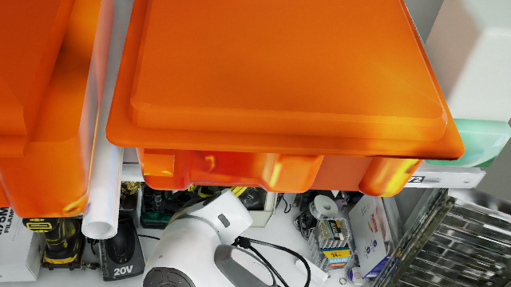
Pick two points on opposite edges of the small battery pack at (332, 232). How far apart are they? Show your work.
True span ≈ 6.0 cm
Endpoints: (332, 218), (334, 247)
Span in the image = √((334 − 332)² + (247 − 218)²) = 29 px
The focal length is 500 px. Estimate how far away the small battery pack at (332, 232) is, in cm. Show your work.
Distance from the camera = focal length × true span ÷ span in the image = 500 × 6.0 ÷ 29 = 103.4 cm
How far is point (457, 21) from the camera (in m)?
0.597
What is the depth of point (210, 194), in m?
1.027
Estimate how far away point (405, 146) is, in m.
0.529
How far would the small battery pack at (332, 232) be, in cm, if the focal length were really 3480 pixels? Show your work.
Distance from the camera = focal length × true span ÷ span in the image = 3480 × 6.0 ÷ 29 = 720.0 cm
